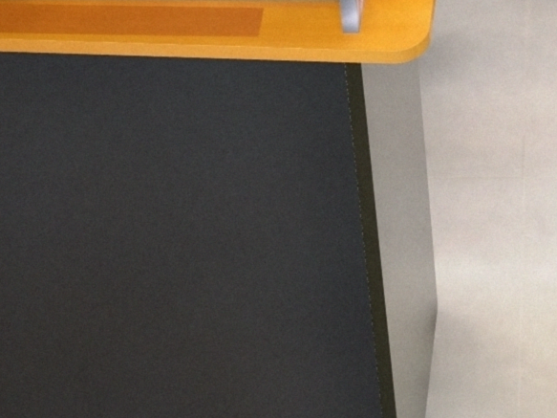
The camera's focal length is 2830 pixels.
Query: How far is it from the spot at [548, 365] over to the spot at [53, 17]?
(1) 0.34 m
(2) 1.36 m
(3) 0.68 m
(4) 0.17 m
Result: 3
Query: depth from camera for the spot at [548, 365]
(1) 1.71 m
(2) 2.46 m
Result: 2
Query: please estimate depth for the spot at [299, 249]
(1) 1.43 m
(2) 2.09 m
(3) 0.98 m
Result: 2
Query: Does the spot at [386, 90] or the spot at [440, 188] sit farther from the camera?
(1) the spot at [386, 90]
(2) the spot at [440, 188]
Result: 2
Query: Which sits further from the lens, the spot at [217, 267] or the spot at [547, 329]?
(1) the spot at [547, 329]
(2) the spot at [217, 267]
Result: 1
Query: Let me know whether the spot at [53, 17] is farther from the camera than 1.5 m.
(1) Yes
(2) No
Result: 1
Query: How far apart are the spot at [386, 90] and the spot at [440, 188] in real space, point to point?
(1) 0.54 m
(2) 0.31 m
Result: 1
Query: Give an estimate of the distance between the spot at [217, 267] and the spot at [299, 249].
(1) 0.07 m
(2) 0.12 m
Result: 1
